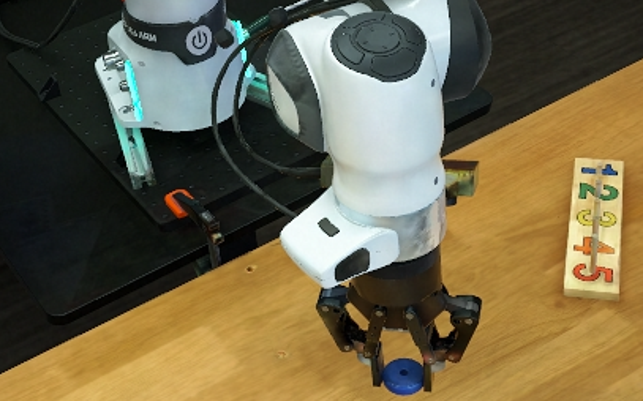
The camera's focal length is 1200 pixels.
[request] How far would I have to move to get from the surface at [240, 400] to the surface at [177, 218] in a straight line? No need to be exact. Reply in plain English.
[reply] Somewhere around 0.3 m.
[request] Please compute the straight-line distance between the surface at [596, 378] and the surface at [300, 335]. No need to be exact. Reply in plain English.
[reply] ~0.3 m
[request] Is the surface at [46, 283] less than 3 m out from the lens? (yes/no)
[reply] yes
